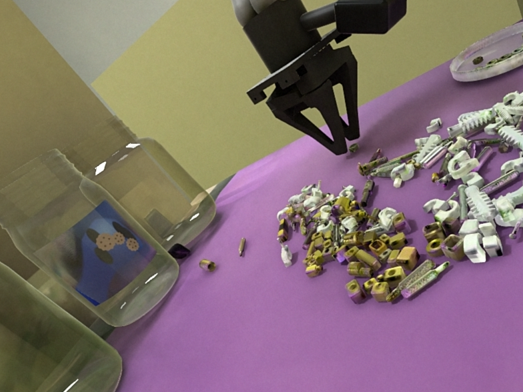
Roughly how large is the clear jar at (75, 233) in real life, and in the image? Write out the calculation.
Physical size ≈ 16.0 cm
Opposite edges: (13, 171), (151, 309)
Size in pixels = √((151 - 13)² + (309 - 171)²) = 195 px
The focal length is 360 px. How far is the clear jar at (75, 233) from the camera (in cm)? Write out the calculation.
Distance = focal length · physical size / size in pixels = 360 · 16.0 / 195 = 29.5 cm
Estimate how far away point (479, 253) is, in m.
0.164
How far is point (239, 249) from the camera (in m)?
0.330
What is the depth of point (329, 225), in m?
0.264
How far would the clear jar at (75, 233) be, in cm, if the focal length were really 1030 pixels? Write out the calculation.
Distance = focal length · physical size / size in pixels = 1030 · 16.0 / 195 = 84.5 cm
